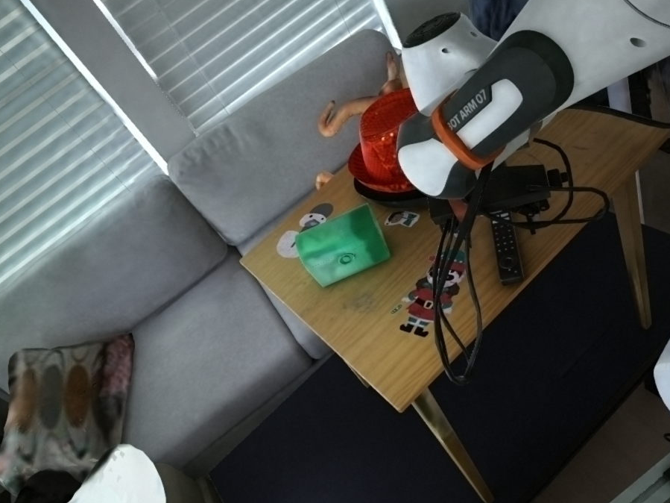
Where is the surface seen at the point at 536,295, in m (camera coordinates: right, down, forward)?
(0.493, 0.108, 1.361)

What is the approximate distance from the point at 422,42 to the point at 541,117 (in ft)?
0.733

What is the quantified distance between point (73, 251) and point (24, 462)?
68.1cm

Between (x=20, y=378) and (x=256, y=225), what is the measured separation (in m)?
0.891

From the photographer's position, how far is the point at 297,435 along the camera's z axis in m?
1.393

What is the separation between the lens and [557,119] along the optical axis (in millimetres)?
977

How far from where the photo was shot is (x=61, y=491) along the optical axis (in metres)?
1.423

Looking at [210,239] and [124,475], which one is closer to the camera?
[124,475]

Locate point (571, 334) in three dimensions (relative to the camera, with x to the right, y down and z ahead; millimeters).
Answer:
(534, 187, 1256)

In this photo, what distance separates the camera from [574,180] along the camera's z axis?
87.0cm

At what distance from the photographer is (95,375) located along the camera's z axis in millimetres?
1737

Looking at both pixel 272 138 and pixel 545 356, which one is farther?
pixel 272 138

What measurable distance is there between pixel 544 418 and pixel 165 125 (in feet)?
4.970

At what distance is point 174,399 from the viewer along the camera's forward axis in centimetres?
168.5

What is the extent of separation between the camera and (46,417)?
1.557 metres

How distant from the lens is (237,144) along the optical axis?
6.179 feet

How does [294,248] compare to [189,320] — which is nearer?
[294,248]
